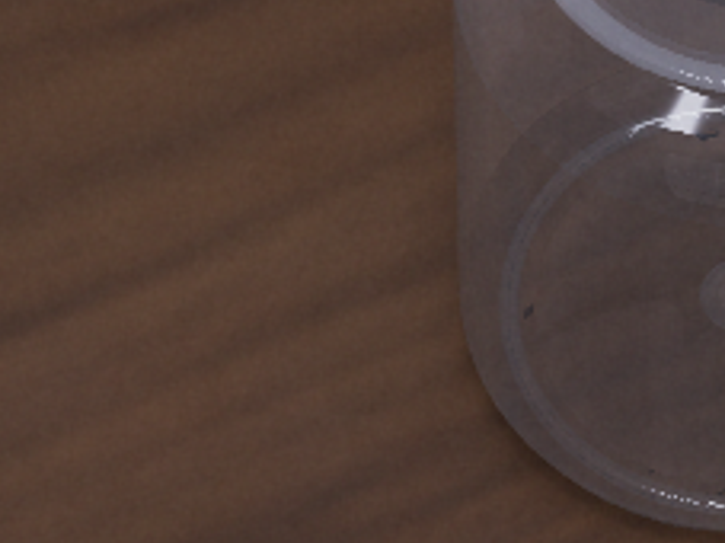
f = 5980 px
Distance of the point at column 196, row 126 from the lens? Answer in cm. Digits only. 50.0
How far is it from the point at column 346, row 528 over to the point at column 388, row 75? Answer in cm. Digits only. 4.3
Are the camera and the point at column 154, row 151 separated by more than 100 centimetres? No.
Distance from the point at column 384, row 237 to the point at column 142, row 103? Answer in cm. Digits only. 2.4
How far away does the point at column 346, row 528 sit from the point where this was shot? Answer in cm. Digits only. 48.1
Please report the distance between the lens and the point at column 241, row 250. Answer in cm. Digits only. 49.4
